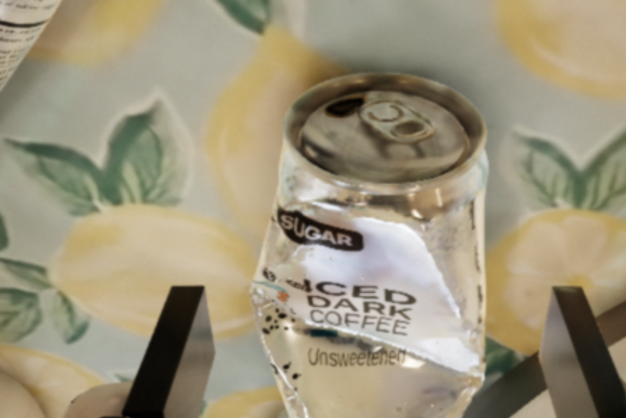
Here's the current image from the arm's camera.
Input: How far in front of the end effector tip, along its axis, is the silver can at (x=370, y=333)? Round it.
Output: around 4 cm
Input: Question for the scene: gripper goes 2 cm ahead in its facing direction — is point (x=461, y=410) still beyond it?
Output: yes
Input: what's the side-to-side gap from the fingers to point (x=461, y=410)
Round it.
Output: right: 3 cm
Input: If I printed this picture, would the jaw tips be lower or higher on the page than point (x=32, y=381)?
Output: higher
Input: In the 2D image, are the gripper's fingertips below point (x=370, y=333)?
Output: no
